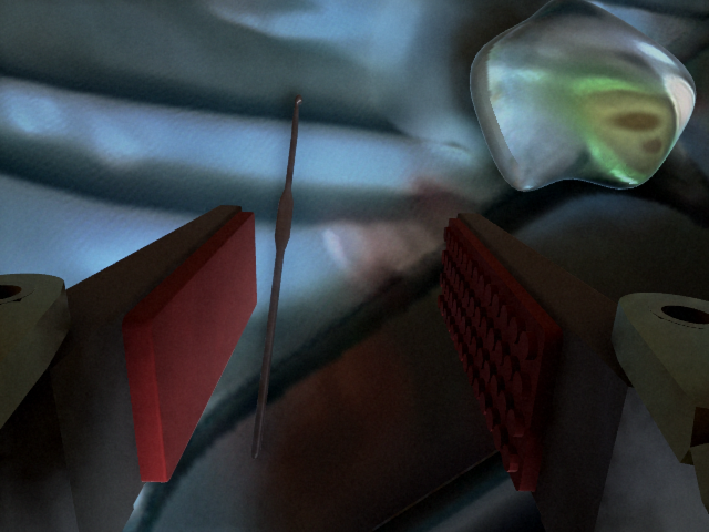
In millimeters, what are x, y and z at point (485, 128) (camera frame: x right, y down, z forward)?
(50, -53, 186)

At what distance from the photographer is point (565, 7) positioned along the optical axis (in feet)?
0.640

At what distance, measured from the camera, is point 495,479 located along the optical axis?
0.113m

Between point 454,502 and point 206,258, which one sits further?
point 454,502

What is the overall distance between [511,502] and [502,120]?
0.421ft

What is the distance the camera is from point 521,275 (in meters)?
0.066

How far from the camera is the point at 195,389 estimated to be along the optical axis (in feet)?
0.220

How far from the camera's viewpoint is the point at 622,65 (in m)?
0.179

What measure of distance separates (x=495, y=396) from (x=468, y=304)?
20 mm

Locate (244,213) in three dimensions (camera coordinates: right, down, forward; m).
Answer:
(-0.023, -0.011, 0.101)

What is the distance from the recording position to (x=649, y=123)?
0.174m

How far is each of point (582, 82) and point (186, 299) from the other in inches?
6.72

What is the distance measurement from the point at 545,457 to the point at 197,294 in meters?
0.048

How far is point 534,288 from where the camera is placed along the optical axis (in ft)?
0.201

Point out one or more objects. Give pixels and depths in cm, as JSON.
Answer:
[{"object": "small translucent packet", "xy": [576, 93], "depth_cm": 17.6}, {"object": "thin rod", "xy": [280, 232], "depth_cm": 17.8}]

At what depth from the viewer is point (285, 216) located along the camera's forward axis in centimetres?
18.1

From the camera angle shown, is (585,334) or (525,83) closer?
(585,334)

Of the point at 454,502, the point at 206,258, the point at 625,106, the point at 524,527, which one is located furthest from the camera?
the point at 625,106
